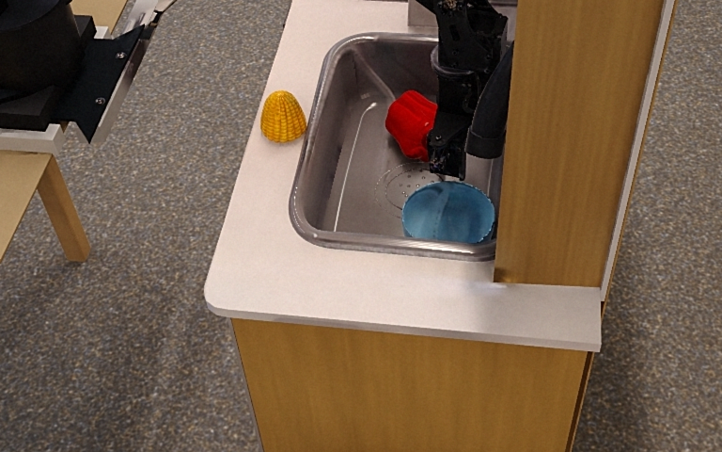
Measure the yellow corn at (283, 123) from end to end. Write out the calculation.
True size: about 4.5 cm
Opposite edges: (283, 90), (283, 142)
Size in pixels = 142 - 90 = 52 px
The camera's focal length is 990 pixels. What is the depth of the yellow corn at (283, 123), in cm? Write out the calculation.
Distance from the camera = focal length * true size / size in pixels = 990 * 4.5 / 52 = 85.7 cm
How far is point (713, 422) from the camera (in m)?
1.274
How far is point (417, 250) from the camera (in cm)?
75.4
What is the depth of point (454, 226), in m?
0.853
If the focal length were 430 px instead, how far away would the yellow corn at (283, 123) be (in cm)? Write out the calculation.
Distance from the camera = focal length * true size / size in pixels = 430 * 4.5 / 52 = 37.2 cm
